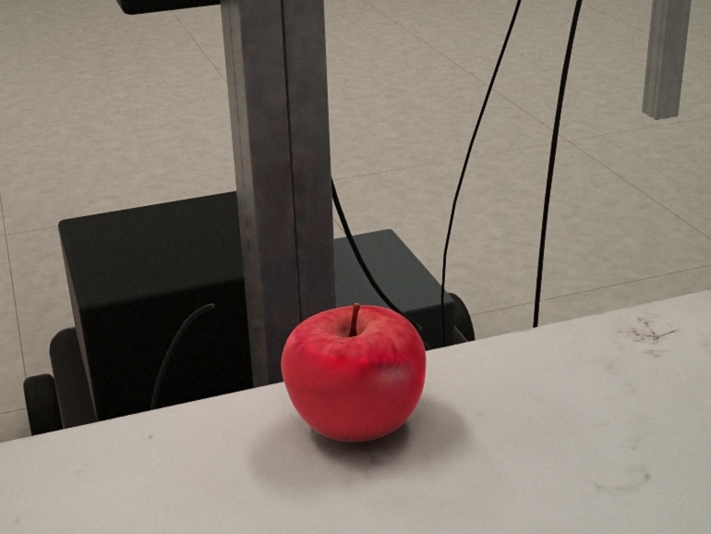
How far away does the red apple seen at 372,355 sit from the point where this was shot? In m, please. No need to be exact. Leave out the unit.
0.56
Which one is more distant from the lens: the point at 299,171 or the point at 317,497?
point at 299,171
Of the point at 54,290 and the point at 195,460, which lies nearer to the camera?
point at 195,460
What's the range from the camera to the point at 565,384? In m, please. No need to be exact. Leave out the unit.
0.63
Checking: how far is the point at 248,509 from my camera right now? In m, please. No need to be exact. Leave out the unit.
0.55
